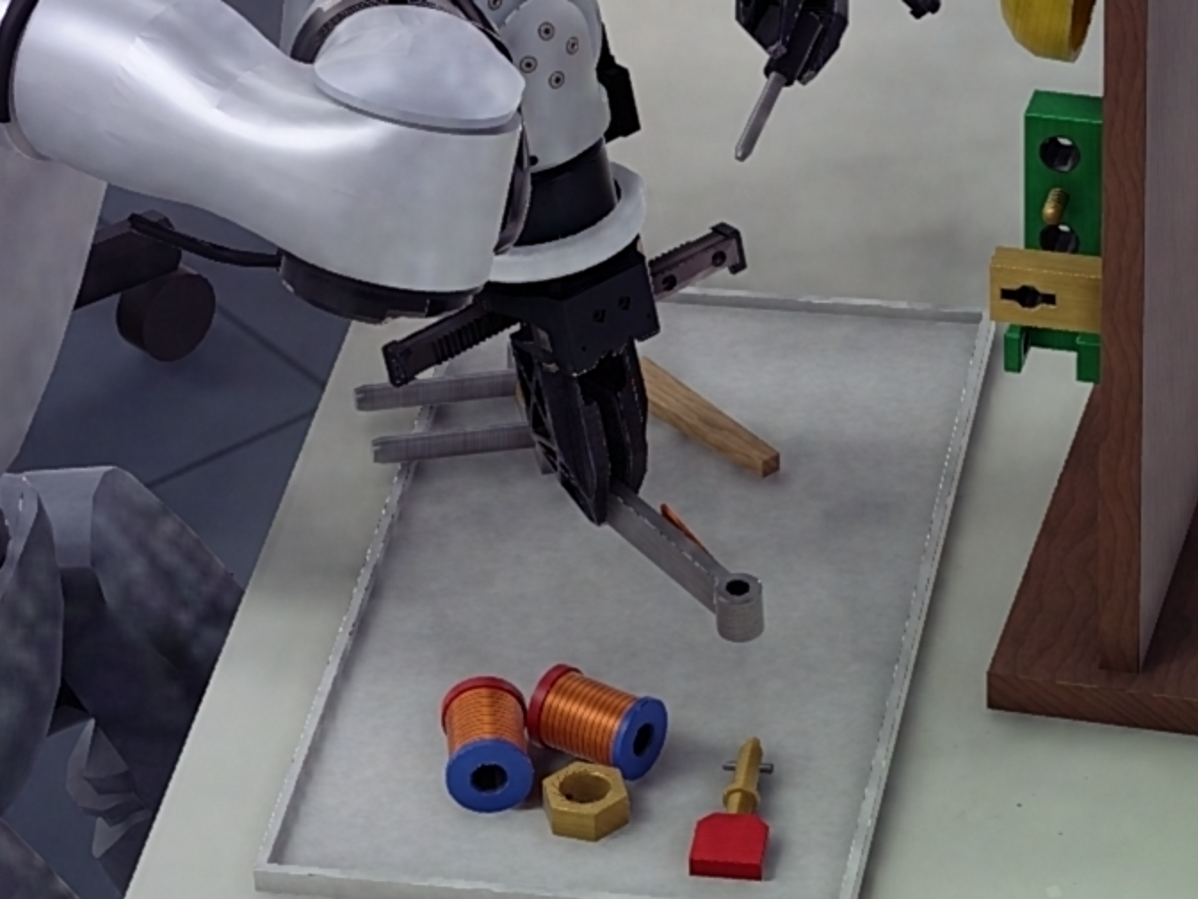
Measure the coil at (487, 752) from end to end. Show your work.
Physical size ≈ 4.7 cm
Edges: (481, 676), (492, 813)
Apparent size = √((492 - 481)² + (813 - 676)²) = 137 px
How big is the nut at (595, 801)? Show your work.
Physical size ≈ 2.8 cm
Edges: (543, 801), (628, 801)
Apparent size = 628 - 543 = 85 px
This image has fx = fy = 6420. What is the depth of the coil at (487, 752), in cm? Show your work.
Distance from the camera = focal length · physical size / apparent size = 6420 · 4.7 / 137 = 220.2 cm
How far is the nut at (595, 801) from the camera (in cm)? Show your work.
Distance from the camera = focal length · physical size / apparent size = 6420 · 2.8 / 85 = 211.5 cm
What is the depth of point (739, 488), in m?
2.269
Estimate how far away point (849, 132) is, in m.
2.468
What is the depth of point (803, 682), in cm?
217.5
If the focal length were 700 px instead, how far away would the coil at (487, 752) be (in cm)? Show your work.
Distance from the camera = focal length · physical size / apparent size = 700 · 4.7 / 137 = 24.0 cm
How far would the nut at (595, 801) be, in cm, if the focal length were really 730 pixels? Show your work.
Distance from the camera = focal length · physical size / apparent size = 730 · 2.8 / 85 = 24.0 cm
